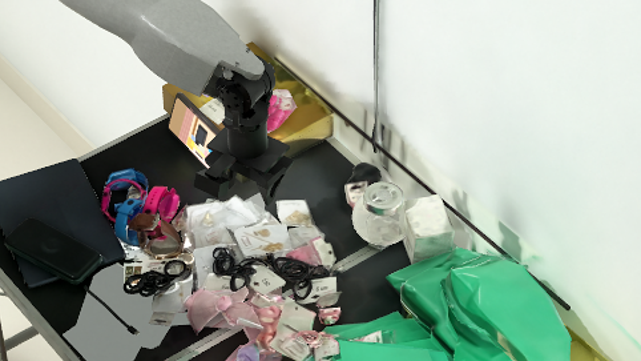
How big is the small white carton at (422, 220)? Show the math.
Physical size ≈ 9.4 cm
Opposite edges: (415, 198), (435, 255)
Size in pixels = √((435 − 415)² + (255 − 198)²) = 60 px
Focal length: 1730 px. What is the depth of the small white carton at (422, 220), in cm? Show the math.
Distance from the camera = focal length × physical size / size in pixels = 1730 × 9.4 / 60 = 271.0 cm
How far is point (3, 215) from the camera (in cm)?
273.4
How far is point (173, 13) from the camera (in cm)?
236.7
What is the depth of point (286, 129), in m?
2.79
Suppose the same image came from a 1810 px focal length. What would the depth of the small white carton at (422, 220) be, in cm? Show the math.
Distance from the camera = focal length × physical size / size in pixels = 1810 × 9.4 / 60 = 283.6 cm
